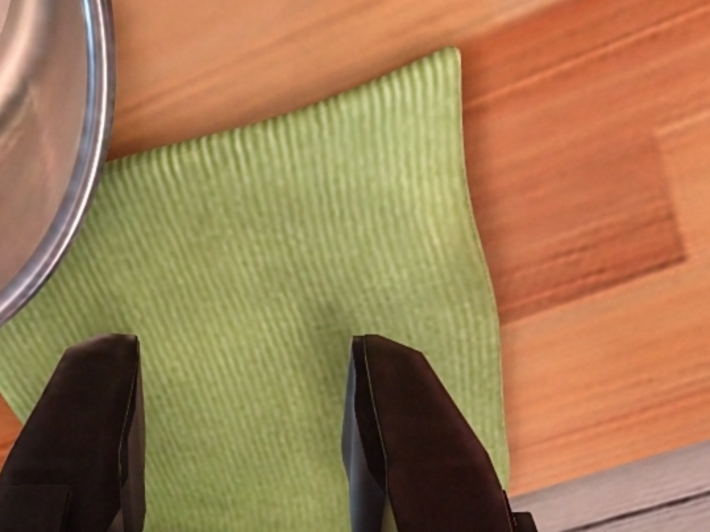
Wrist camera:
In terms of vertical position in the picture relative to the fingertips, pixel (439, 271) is further up.
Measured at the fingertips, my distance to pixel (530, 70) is 0.07 metres.
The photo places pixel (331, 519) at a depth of 0.22 metres.
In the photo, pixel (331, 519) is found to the right of the gripper.
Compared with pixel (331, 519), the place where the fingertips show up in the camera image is higher.
